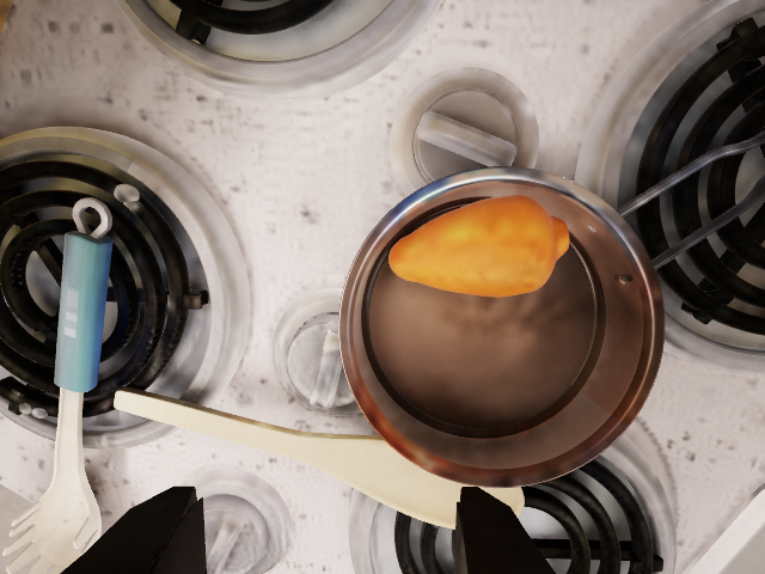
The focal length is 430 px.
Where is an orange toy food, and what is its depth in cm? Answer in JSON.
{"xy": [477, 252], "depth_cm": 12.5}
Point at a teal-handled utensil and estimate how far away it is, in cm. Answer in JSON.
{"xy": [53, 527], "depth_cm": 19.4}
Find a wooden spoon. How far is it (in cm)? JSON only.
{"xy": [392, 470], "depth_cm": 15.9}
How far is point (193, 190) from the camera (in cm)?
16.1
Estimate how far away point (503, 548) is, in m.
0.074
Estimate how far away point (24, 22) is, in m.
0.164
